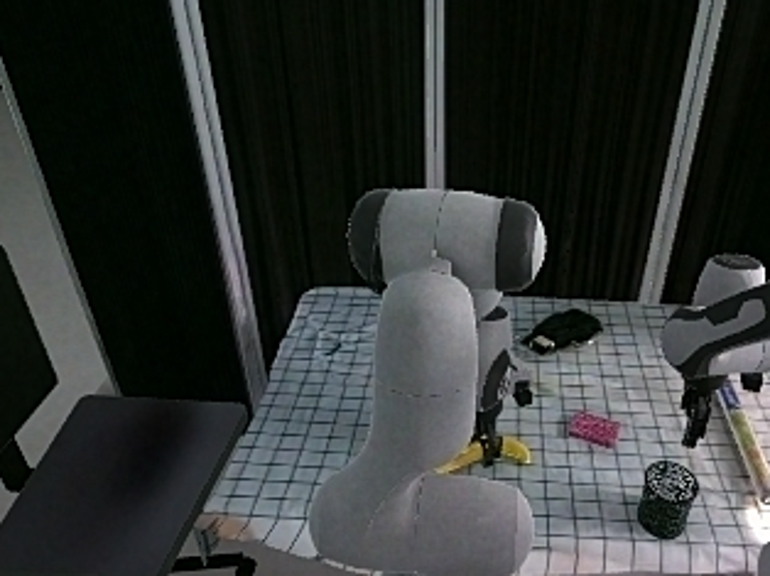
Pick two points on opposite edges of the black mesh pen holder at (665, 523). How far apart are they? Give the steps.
Actual size ≈ 13.0 cm
Edges: (659, 538), (676, 463)
Apparent size = √((676 - 659)² + (538 - 463)²) = 77 px
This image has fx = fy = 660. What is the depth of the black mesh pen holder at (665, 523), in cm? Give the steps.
Depth = focal length × actual size / apparent size = 660 × 13.0 / 77 = 111.4 cm
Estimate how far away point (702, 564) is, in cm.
113.1
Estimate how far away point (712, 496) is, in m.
1.219
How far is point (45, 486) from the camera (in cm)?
150.9
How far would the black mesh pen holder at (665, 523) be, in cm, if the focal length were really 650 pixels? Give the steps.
Depth = focal length × actual size / apparent size = 650 × 13.0 / 77 = 109.7 cm
